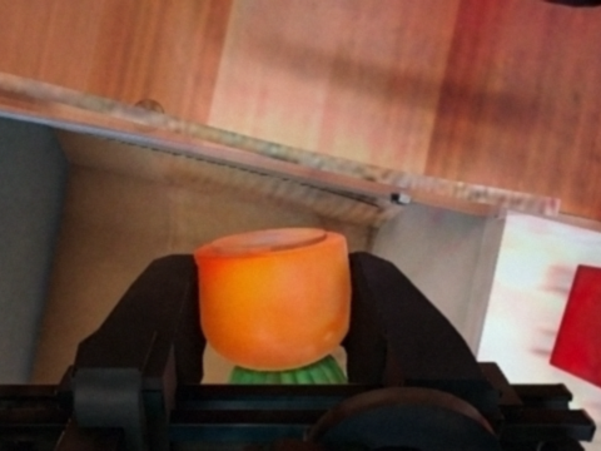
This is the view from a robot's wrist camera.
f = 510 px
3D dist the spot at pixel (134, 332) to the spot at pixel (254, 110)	0.07 meters.
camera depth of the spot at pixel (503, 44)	0.15 meters.
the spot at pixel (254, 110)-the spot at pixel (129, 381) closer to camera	The spot at pixel (129, 381).
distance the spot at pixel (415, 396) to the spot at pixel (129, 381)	0.04 meters.
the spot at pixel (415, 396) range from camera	0.07 meters.
